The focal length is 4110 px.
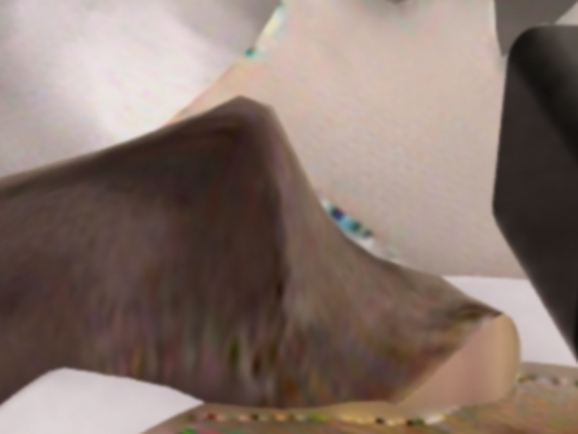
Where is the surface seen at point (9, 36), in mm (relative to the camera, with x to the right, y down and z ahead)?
(-46, -30, 680)

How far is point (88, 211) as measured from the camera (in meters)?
0.586

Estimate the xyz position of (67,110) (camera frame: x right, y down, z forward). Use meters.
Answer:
(-0.036, -0.017, 0.674)

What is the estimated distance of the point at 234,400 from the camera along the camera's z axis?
588 mm

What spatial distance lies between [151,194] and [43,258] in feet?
0.058

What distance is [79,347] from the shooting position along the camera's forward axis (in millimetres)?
583

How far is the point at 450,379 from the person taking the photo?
1.943 ft

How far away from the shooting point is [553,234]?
0.384 metres

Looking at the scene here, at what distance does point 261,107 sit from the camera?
1.920 ft

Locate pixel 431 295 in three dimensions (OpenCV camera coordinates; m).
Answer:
(0.021, 0.011, 0.598)

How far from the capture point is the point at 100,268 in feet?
1.916

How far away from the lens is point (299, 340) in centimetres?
58.9

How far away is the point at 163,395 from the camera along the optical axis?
0.586 m
